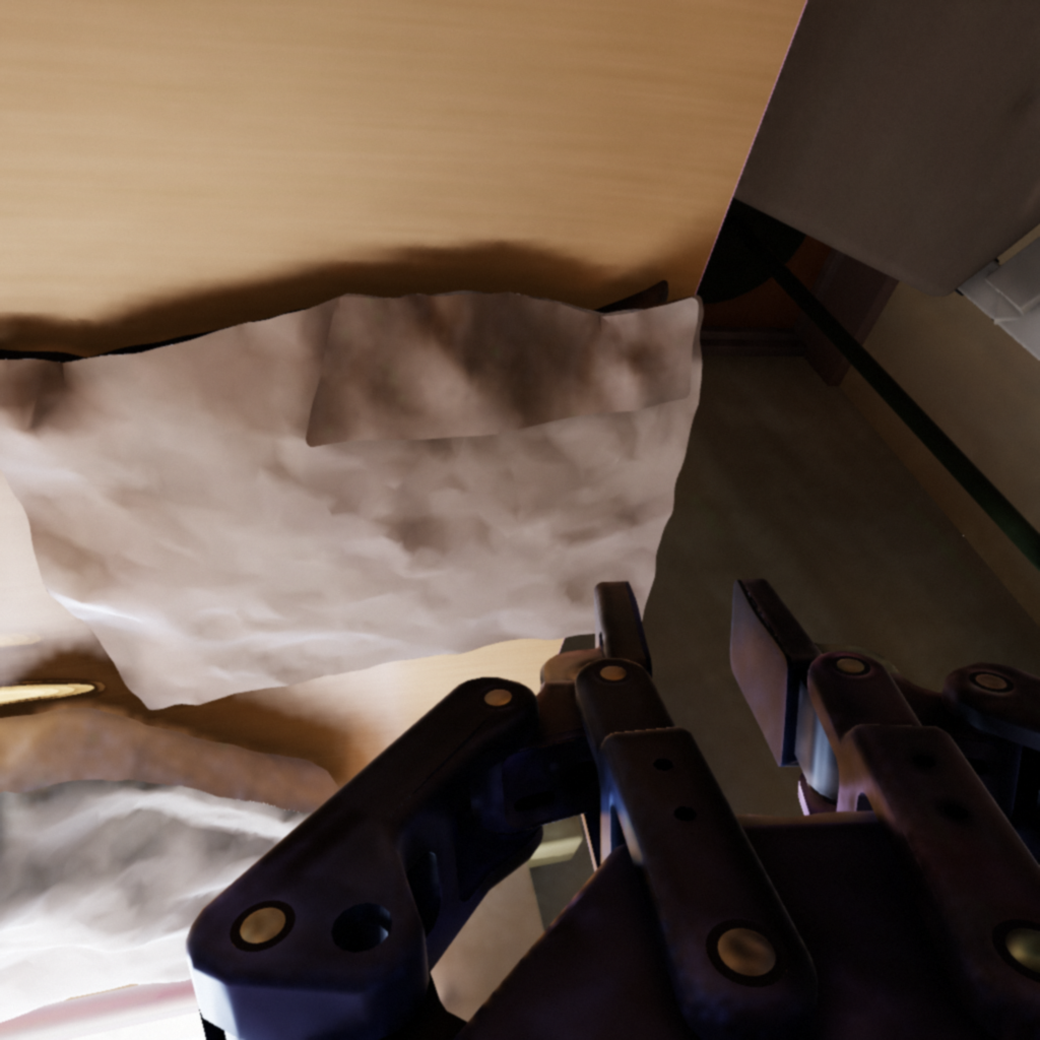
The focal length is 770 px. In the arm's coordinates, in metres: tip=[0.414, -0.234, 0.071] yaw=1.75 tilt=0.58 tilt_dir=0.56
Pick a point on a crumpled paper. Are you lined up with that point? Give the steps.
Crumpled paper: at (254, 461)
Going straight down, the gripper lands at: (608, 470)
Offset right in the image ≈ -0.083 m
Offset up in the image ≈ 0.025 m
Image right, in the arm's axes = (cos(yaw), sin(yaw)) = (cos(1.75), sin(1.75)) = (-0.178, 0.984)
Image up, in the arm's axes = (-sin(yaw), cos(yaw)) = (-0.984, -0.178)
Move = offset right * image right + offset up * image up = -0.083 * (-0.178, 0.984) + 0.025 * (-0.984, -0.178) = (-0.010, -0.086) m
Target = tip + move = (0.414, -0.234) + (-0.010, -0.086) = (0.404, -0.320) m
Length of the move = sqrt((-0.010)^2 + (-0.086)^2) = 0.087 m
Lined up (within 0.02 m)? 0.087 >= 0.02, so no
